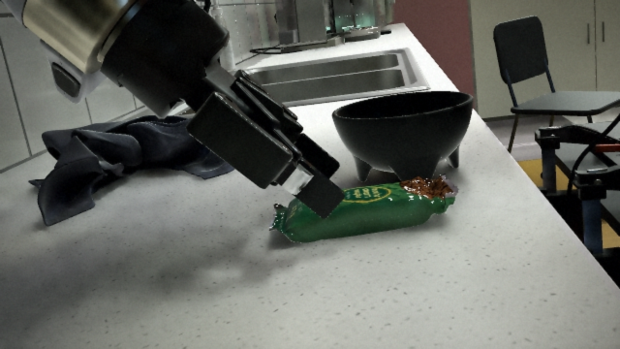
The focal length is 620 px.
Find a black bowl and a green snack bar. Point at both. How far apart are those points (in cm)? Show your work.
Black bowl: at (382, 142), depth ≈ 49.2 cm
Green snack bar: at (379, 205), depth ≈ 41.4 cm
Gap in the image plane ≈ 4.7 cm
Depth gap = 49.2 − 41.4 = 7.8 cm
Total distance = √(gap in the image plane² + depth gap²) = √(4.7² + 7.8²) = 9.1 cm
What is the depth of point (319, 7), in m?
2.296
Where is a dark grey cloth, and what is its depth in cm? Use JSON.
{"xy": [145, 137], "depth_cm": 68.7}
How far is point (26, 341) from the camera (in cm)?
33.7
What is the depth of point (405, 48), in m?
1.735
